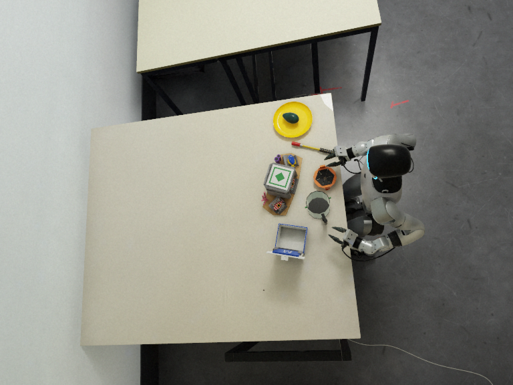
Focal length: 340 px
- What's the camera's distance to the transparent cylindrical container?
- About 5.4 feet.
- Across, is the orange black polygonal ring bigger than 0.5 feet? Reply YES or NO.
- NO.
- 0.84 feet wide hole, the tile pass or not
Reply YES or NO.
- YES.
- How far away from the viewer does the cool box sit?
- About 5.3 feet.
